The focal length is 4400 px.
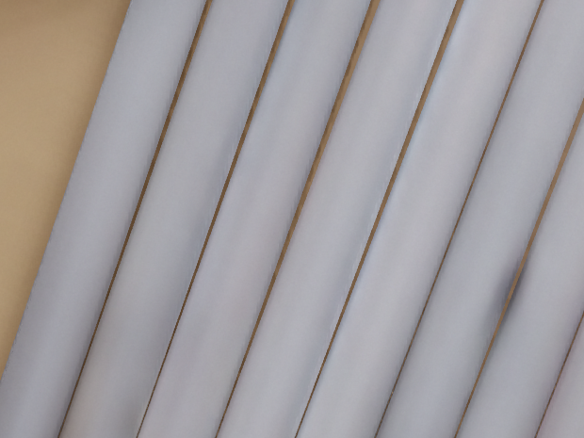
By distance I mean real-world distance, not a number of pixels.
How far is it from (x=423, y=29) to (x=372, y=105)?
0.012 metres

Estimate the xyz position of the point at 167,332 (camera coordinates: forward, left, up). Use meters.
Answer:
(0.546, 0.015, -0.014)

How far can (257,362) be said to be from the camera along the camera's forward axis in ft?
1.785

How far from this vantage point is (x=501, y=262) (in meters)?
0.547

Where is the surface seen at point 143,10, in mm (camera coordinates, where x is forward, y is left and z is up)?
(553, 19, 26)

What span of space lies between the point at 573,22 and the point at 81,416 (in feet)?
0.260

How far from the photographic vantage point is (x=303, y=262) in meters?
0.546

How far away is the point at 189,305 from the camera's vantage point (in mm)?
546

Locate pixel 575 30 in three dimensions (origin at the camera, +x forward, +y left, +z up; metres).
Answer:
(0.552, -0.036, 0.024)

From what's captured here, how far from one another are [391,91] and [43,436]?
0.061m

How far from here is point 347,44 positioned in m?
0.554

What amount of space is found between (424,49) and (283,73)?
0.018 m

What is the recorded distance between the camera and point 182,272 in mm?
547

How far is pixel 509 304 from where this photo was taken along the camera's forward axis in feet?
1.801

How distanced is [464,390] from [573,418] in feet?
0.046

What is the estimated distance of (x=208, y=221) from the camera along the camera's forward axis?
0.550 metres

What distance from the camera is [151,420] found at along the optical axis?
1.782 ft
